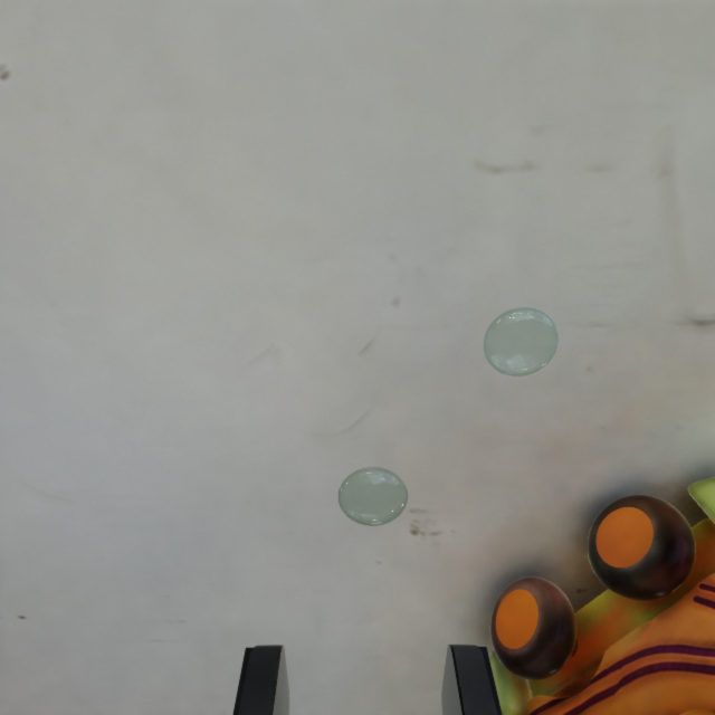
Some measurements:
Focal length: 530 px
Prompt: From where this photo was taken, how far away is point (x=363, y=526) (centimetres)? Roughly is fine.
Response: It's roughly 17 cm from the lens.

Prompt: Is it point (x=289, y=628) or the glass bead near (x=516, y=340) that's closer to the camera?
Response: The glass bead near (x=516, y=340), I think.

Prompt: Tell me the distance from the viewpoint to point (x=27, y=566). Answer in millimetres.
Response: Roughly 177 mm from the viewpoint.

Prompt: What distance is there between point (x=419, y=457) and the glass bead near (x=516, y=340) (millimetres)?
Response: About 48 mm apart.

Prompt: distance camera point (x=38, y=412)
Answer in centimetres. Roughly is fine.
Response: Maybe 15 cm.

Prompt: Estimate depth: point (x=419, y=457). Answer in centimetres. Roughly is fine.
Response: 16 cm.

